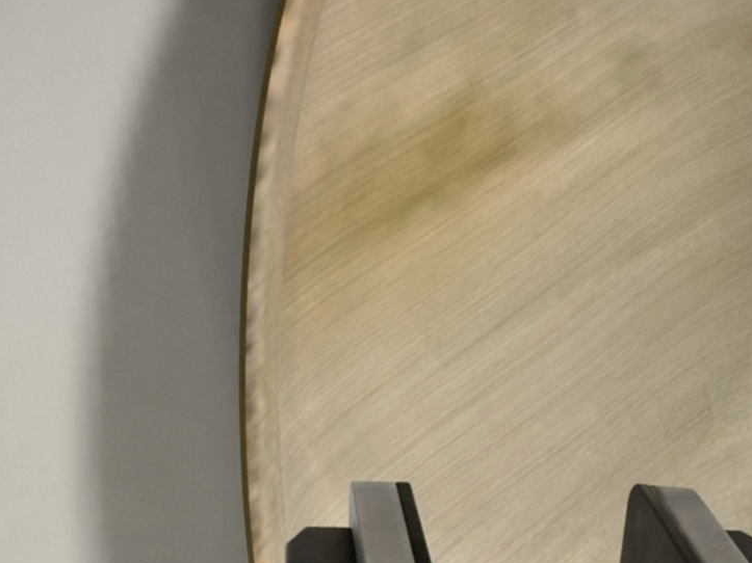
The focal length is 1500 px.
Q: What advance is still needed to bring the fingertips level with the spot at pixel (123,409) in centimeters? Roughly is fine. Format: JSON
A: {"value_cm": 9}
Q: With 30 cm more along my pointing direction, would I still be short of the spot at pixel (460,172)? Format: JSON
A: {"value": false}
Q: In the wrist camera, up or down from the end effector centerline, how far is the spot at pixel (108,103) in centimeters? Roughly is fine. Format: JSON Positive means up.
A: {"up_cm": 4}
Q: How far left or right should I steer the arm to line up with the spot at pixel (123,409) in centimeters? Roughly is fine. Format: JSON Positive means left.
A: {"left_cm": 5}
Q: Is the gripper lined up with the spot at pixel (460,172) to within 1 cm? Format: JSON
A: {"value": false}
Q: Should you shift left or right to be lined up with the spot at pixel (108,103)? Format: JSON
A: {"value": "left"}
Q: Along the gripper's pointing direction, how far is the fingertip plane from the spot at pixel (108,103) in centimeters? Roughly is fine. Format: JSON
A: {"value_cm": 9}
